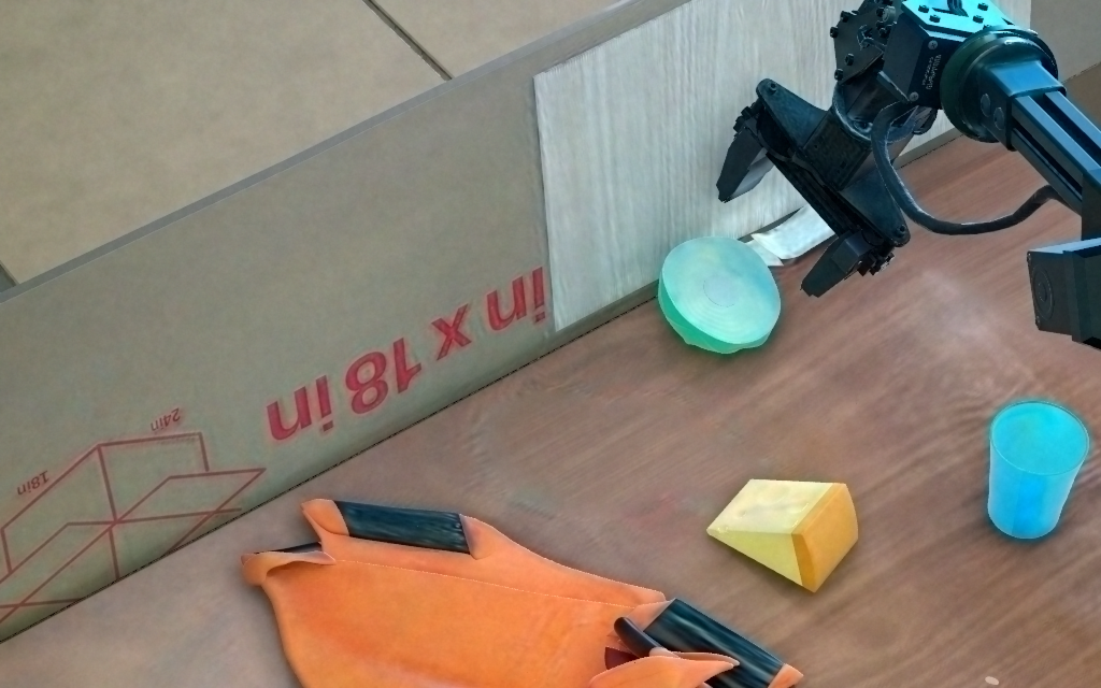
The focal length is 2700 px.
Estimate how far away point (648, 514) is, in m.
1.22
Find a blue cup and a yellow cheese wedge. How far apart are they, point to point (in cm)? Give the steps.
Blue cup: pixel (1033, 443), depth ≈ 121.1 cm
Yellow cheese wedge: pixel (808, 552), depth ≈ 117.3 cm
Offset across the image ≈ 11.5 cm
Depth offset = 121.1 - 117.3 = 3.8 cm
Straight-line distance = √(offset across the image² + depth offset²) = √(11.5² + 3.8²) = 12.1 cm
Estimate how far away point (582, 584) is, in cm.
117.9
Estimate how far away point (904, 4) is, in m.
1.10
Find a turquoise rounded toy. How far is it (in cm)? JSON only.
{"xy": [712, 297], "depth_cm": 126.9}
